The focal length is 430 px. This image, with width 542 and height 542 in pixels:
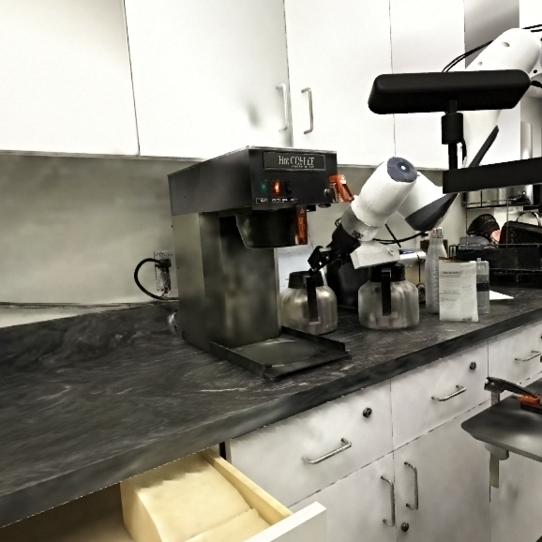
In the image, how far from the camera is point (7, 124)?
0.744 metres

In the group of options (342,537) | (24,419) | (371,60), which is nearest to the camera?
(24,419)

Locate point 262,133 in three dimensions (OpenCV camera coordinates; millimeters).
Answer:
(-21, -328, 1046)

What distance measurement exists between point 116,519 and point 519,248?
5.379ft

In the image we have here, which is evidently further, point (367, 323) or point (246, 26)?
point (367, 323)

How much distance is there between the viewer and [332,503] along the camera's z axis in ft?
2.746

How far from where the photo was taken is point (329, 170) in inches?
35.62

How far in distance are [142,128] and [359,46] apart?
70.3 centimetres

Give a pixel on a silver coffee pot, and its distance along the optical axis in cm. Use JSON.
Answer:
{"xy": [377, 309], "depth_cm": 115.5}

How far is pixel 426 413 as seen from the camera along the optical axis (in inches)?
39.57

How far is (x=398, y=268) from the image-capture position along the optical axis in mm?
1165

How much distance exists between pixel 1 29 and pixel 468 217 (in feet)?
6.640

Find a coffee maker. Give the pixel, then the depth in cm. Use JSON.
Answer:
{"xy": [275, 194], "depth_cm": 83.1}

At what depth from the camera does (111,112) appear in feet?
2.763

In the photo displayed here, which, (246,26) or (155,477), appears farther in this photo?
(246,26)

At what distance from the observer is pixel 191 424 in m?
0.662

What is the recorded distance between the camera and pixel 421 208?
930 mm

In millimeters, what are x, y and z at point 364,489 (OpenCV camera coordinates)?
(193, 451, 889)

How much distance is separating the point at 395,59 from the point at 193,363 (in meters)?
1.059
